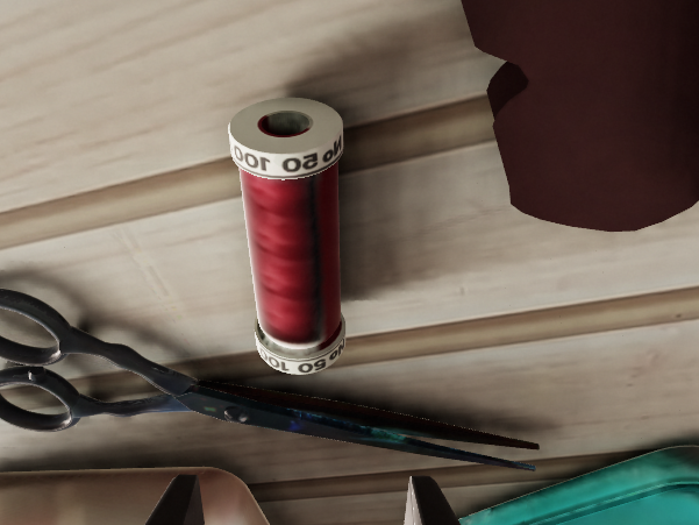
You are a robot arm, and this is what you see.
The red thread spool located at 263,140 is the target. How far do I shift sideways and vertically to align? Measure in mm.
Correction is 7 millimeters to the left and 37 millimeters up.
What distance along the pointing axis separates the jaws from the red thread spool located at 263,140? Measure in mm.
Around 43 millimeters to go.
Tool tip moves 140 millimeters along its heading. Still short of the spot at 298,384 afterwards?
No.
